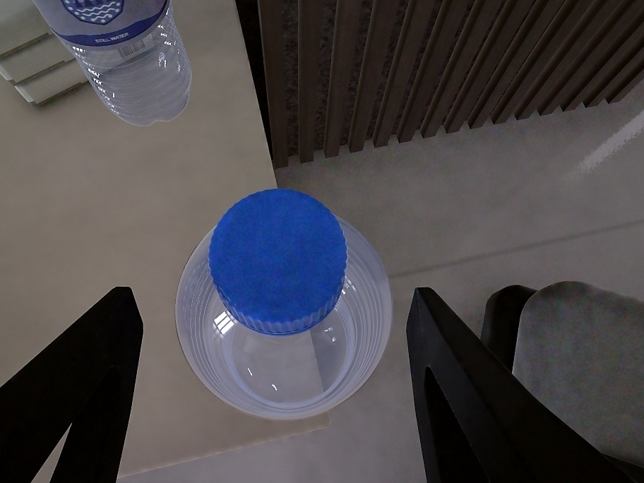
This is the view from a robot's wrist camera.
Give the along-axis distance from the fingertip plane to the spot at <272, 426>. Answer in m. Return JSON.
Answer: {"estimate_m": 0.060}
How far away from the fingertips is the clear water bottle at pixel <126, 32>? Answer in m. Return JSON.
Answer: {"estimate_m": 0.199}
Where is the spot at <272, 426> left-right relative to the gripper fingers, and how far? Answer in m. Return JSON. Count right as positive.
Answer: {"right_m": -0.008}
